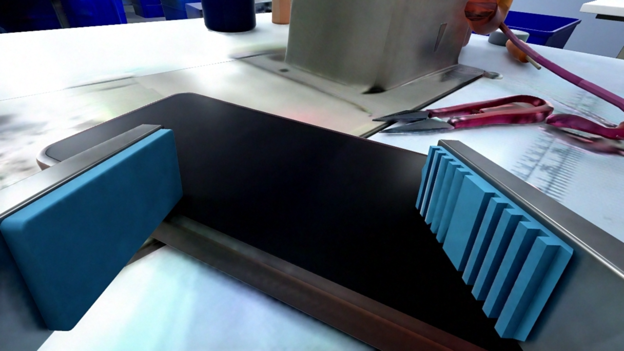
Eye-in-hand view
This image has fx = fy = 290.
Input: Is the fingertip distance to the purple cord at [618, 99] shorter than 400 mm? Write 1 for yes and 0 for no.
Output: 1
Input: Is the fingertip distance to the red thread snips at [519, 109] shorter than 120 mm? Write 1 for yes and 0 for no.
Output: 0
